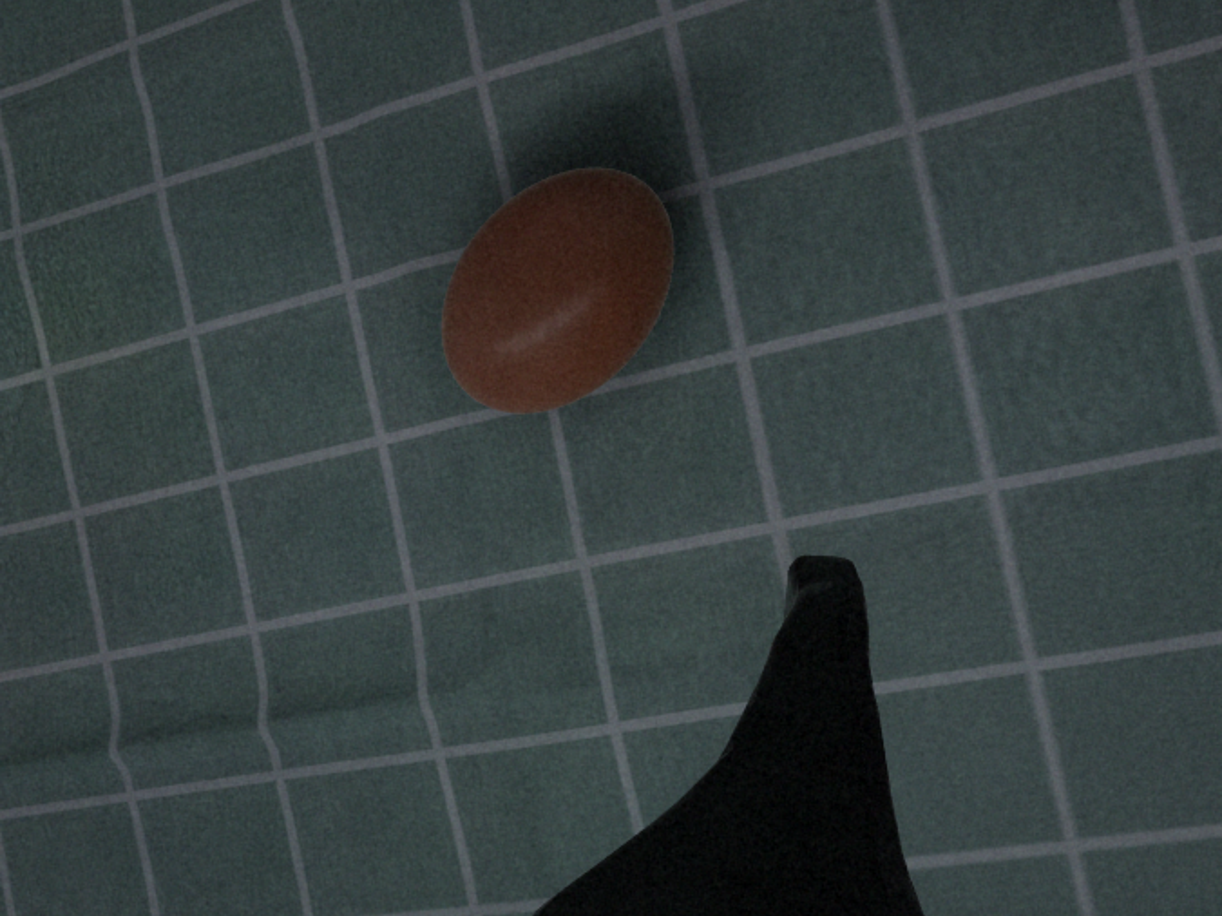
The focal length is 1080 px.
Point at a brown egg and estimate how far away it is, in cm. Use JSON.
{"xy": [567, 333], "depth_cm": 21.3}
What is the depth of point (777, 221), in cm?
24.1
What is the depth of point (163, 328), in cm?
28.3
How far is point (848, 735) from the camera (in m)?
0.08
